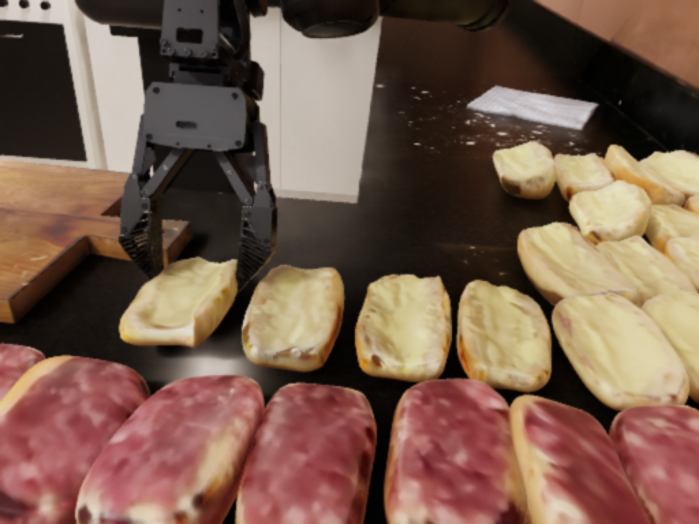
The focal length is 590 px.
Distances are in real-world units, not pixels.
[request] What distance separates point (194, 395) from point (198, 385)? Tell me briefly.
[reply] About 1.1 centimetres apart.
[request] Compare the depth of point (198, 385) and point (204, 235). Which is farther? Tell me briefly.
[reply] Point (204, 235) lies farther out.
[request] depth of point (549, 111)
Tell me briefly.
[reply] Point (549, 111) sits about 109.5 centimetres away.
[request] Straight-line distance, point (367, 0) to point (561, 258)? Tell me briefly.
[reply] About 29.8 centimetres, straight-line.
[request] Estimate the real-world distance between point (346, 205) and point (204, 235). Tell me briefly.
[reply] approx 17.3 centimetres
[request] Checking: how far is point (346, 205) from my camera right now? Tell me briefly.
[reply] Around 69.6 centimetres.
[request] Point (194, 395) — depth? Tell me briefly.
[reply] It's 35.7 centimetres away.
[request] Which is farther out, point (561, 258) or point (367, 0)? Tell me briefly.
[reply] Probably point (561, 258).
